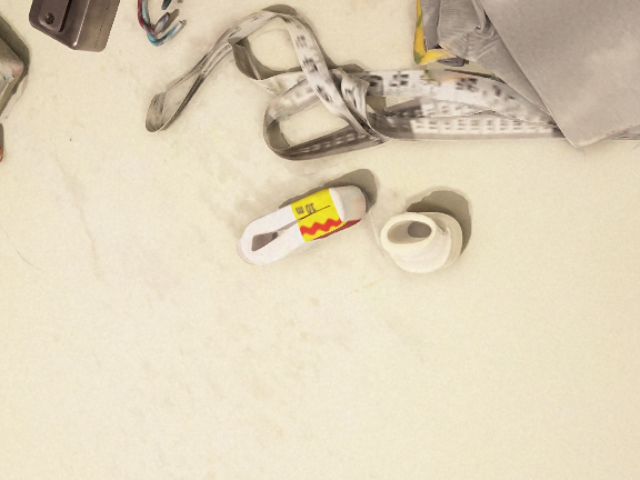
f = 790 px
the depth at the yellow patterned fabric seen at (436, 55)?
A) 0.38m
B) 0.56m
B)
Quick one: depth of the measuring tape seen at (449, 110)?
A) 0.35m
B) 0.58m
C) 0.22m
B)
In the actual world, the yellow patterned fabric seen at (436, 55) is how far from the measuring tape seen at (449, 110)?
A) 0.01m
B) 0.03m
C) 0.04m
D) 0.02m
C)
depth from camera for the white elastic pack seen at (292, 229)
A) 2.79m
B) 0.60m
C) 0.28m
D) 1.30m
B)
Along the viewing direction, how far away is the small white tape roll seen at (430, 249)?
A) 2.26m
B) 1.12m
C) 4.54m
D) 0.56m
D)
